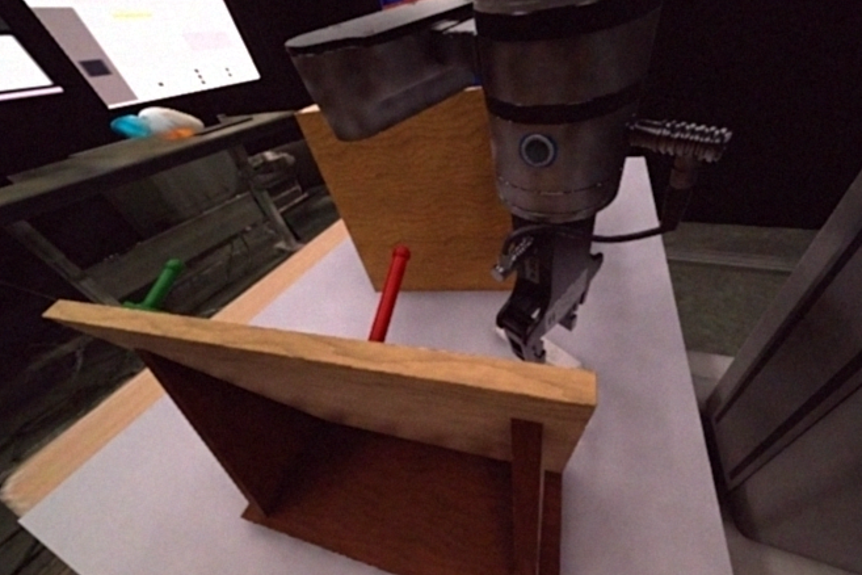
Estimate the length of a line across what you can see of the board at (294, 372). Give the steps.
Physical size ≈ 23.2 cm
Edges: (117, 307), (563, 471)
Size in pixels = √((563 - 117)² + (471 - 307)²) = 475 px
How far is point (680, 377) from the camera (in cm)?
26.1
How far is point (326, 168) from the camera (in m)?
0.302
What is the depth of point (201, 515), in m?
0.228
